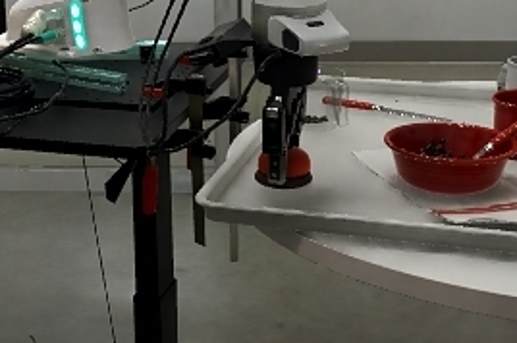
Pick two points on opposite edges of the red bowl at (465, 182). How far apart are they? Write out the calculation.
Real size: about 13.7 cm
Edges: (393, 158), (508, 158)
Size in pixels = 508 - 393 = 115 px
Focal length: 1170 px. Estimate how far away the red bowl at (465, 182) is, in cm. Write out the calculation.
Distance = focal length * real size / size in pixels = 1170 * 13.7 / 115 = 139.4 cm
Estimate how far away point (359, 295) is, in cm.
288.0
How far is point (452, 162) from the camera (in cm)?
140.7
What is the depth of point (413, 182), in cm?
145.9
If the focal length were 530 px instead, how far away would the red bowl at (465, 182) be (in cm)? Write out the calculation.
Distance = focal length * real size / size in pixels = 530 * 13.7 / 115 = 63.1 cm
